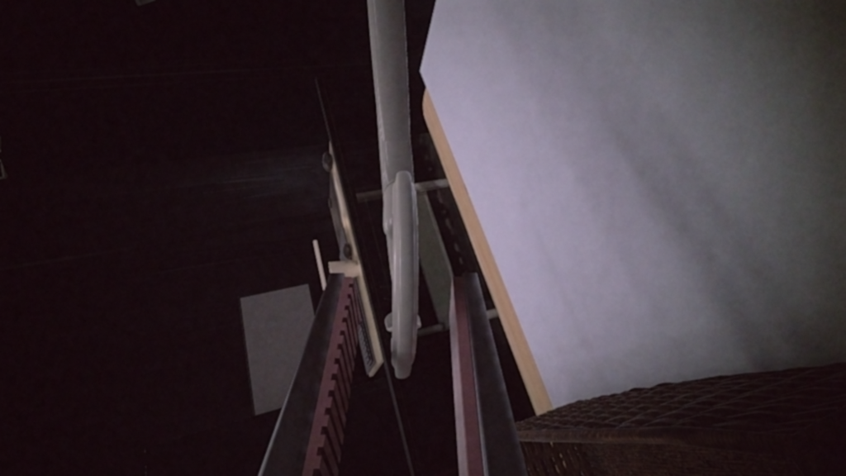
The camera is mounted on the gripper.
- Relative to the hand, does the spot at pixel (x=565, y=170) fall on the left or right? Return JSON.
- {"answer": "right"}
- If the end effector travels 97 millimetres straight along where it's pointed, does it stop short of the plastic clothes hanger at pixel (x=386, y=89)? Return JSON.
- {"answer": false}
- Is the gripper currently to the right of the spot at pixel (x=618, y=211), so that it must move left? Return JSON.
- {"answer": false}
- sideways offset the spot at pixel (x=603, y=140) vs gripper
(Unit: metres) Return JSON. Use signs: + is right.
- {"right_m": 0.170}
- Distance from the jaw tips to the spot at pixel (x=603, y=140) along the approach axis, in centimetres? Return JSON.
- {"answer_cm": 25.6}
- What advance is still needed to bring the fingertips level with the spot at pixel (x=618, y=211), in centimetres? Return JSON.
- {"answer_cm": 21.2}
